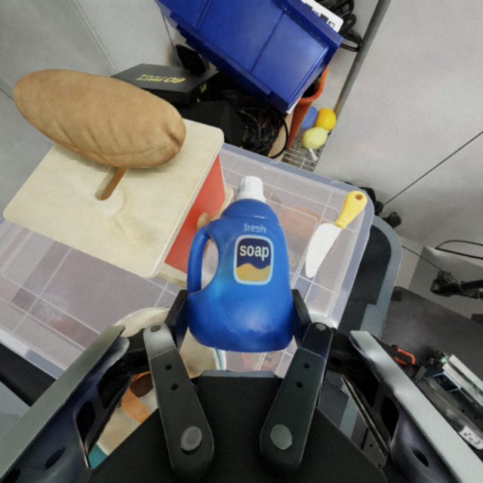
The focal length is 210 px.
Is the brown oval toy at <121, 124> left or right of the robot hand?
Left.
Would the gripper still be short of the knife at <329, 232> after advancing 30 cm in the direction it points?
No.
What distance along the pointing axis separates the jaws from the brown oval toy at <121, 124>?
Roughly 1.2 cm.
L/R offset to the knife at <329, 232> from the tips?
Right 11.4 cm.
Up or down, going by the wrist camera, to point the end effector at the knife at <329, 232>?
Up.
